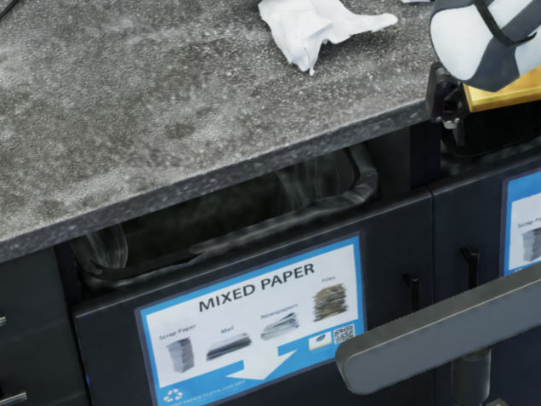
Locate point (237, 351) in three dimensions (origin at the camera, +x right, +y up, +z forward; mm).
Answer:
(-41, -184, 2268)

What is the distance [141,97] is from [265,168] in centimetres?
17.4

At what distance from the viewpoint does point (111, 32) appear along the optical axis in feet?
7.13

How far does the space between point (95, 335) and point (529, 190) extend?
1.851 ft

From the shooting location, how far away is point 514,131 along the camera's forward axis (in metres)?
2.78

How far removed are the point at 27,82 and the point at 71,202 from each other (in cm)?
20.4

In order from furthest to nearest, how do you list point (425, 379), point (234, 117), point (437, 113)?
1. point (425, 379)
2. point (234, 117)
3. point (437, 113)

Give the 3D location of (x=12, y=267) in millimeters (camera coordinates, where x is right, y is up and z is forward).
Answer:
(-286, -72, 2018)

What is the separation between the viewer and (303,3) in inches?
83.17

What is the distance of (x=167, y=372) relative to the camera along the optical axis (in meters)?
2.25

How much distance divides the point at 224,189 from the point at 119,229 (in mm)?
181

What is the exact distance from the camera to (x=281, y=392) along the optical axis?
93.15 inches

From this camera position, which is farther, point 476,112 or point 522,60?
point 476,112

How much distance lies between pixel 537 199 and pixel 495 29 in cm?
82.2

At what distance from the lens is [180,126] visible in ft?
6.76

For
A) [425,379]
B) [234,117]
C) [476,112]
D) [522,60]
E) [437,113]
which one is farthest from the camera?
[476,112]

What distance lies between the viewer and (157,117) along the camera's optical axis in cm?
207.2

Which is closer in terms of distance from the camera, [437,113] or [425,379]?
[437,113]

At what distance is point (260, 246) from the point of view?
7.114 feet

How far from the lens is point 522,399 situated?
2596mm

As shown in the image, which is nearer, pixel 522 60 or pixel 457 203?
pixel 522 60

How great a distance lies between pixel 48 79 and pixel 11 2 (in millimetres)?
142

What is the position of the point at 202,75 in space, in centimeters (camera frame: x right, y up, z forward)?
(-7.9, 14.8, 211.3)
